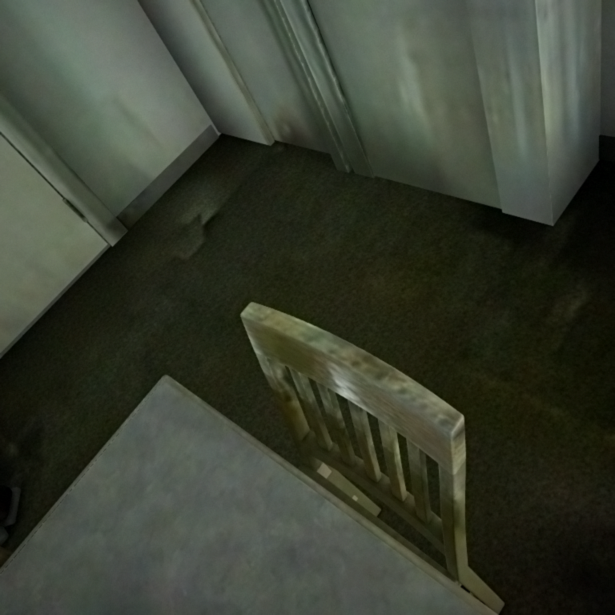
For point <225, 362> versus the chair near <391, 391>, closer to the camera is the chair near <391, 391>.
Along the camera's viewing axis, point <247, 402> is 1.95 metres out.
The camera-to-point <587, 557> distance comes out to 1.31 metres.
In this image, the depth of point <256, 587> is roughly 0.80 metres.
